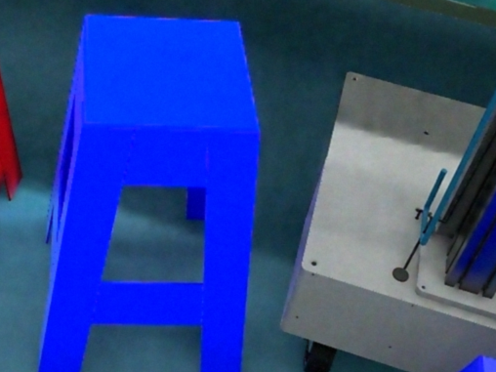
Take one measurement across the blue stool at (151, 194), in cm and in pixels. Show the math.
Physical size: about 57.7 cm
Endpoints: (144, 324), (162, 18)
Size in pixels = sqrt((162 - 144)^2 + (324 - 18)^2) = 307 px
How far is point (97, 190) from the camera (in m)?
1.394
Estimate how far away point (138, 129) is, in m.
1.319
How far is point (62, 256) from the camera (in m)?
1.483
